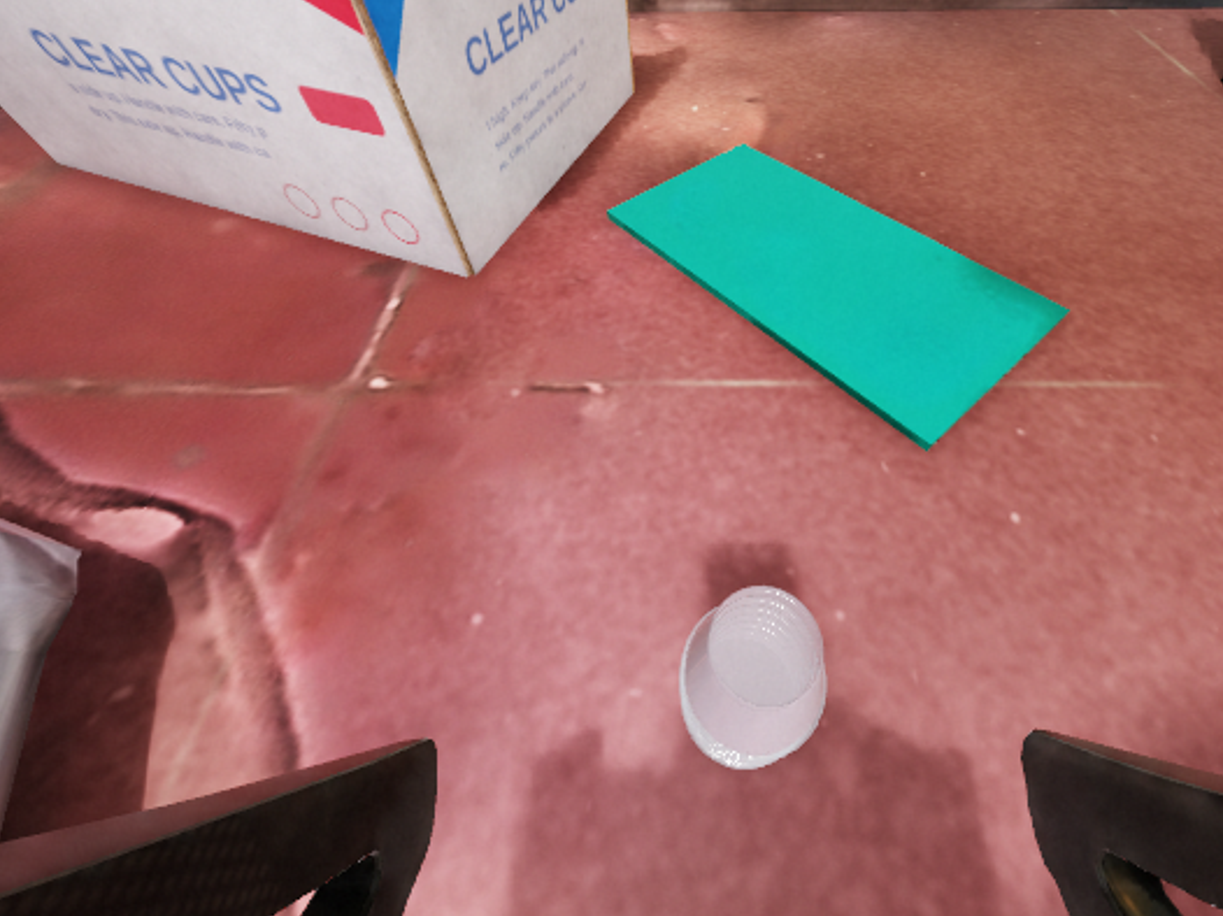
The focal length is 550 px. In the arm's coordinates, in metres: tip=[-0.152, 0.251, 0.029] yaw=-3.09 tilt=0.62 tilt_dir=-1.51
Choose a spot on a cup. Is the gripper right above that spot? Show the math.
Cup: at (761, 638)
Spot straight below the gripper: (710, 795)
Error right in the image ≈ 0.010 m
Error up in the image ≈ 0.028 m
Image right, in the arm's axes = (cos(yaw), sin(yaw)) = (cos(-3.09), sin(-3.09)) = (-0.999, -0.052)
Image up, in the arm's axes = (-sin(yaw), cos(yaw)) = (0.052, -0.999)
Move = error right · image right + error up · image up = 0.010 · (-0.999, -0.052) + 0.028 · (0.052, -0.999) = (-0.009, -0.028) m
Goal = tip + move = (-0.152, 0.251) + (-0.009, -0.028) = (-0.161, 0.223) m
Distance to move = √((-0.009)² + (-0.028)²) = 0.029 m
Lined up (within 0.02 m)? 0.029 ≥ 0.02, so no
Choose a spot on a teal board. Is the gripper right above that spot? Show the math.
Teal board: at (889, 310)
Spot straight below the gripper: (710, 795)
Error right in the image ≈ 0.100 m
Error up in the image ≈ 0.209 m
Image right, in the arm's axes = (cos(yaw), sin(yaw)) = (cos(-3.09), sin(-3.09)) = (-0.999, -0.052)
Image up, in the arm's axes = (-sin(yaw), cos(yaw)) = (0.052, -0.999)
Move = error right · image right + error up · image up = 0.100 · (-0.999, -0.052) + 0.209 · (0.052, -0.999) = (-0.089, -0.214) m
Goal = tip + move = (-0.152, 0.251) + (-0.089, -0.214) = (-0.241, 0.037) m
Distance to move = √((-0.089)² + (-0.214)²) = 0.232 m
Lined up (within 0.02 m)? 0.232 ≥ 0.02, so no
